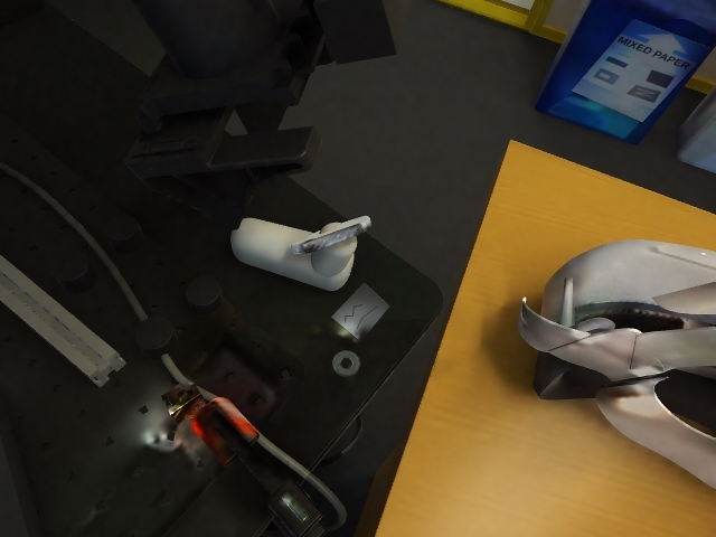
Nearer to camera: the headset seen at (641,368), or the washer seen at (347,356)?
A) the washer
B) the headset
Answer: B) the headset
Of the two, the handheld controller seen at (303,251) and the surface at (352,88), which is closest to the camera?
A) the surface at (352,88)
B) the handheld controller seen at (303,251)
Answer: B) the handheld controller seen at (303,251)
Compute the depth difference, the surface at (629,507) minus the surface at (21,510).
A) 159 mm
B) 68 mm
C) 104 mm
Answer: B) 68 mm
